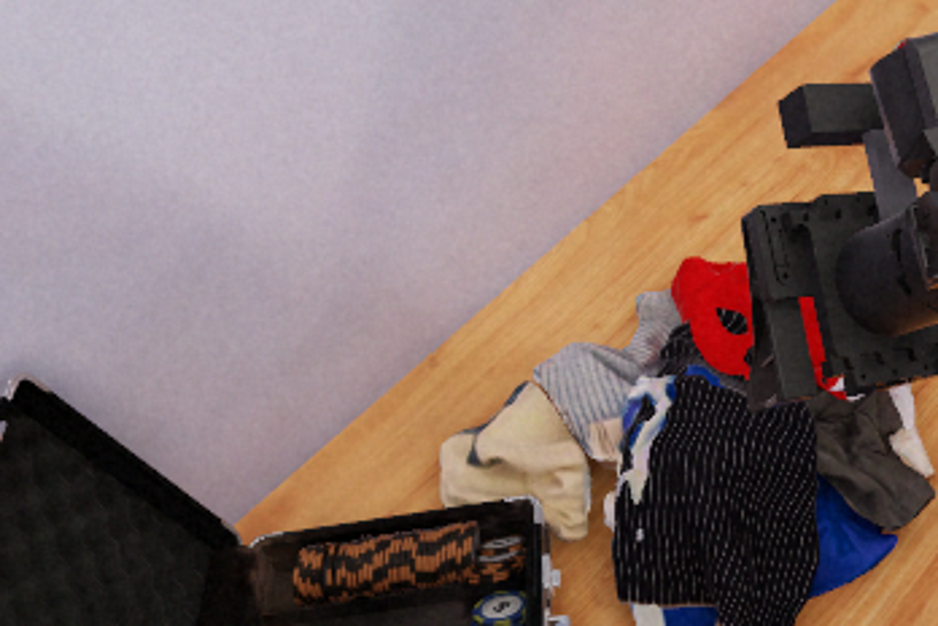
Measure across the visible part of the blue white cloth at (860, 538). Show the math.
Physical span ≈ 5.2 cm
Opposite edges: (819, 536), (897, 541)
Span in the image = √((897 − 819)² + (541 − 536)²) = 78 px
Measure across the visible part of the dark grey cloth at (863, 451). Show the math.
Physical span ≈ 9.8 cm
Opposite edges: (840, 399), (897, 528)
Span in the image = √((897 − 840)² + (528 − 399)²) = 141 px
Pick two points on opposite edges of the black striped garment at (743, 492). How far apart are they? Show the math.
Physical span ≈ 11.7 cm
Opposite edges: (647, 462), (816, 515)
Span in the image = √((816 − 647)² + (515 − 462)²) = 177 px
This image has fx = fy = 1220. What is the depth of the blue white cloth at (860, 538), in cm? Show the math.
Distance from the camera = focal length × physical span / span in the image = 1220 × 5.2 / 78 = 81.3 cm
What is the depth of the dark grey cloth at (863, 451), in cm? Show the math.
Distance from the camera = focal length × physical span / span in the image = 1220 × 9.8 / 141 = 84.8 cm
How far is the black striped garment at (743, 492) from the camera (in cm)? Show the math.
Distance from the camera = focal length × physical span / span in the image = 1220 × 11.7 / 177 = 80.6 cm
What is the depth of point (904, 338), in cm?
62.6
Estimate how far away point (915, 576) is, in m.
0.795
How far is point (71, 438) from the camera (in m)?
0.754
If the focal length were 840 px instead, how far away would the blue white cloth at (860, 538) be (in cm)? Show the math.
Distance from the camera = focal length × physical span / span in the image = 840 × 5.2 / 78 = 56.0 cm
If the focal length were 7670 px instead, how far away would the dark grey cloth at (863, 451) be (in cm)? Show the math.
Distance from the camera = focal length × physical span / span in the image = 7670 × 9.8 / 141 = 533.1 cm
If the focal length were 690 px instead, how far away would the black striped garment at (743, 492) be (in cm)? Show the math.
Distance from the camera = focal length × physical span / span in the image = 690 × 11.7 / 177 = 45.6 cm
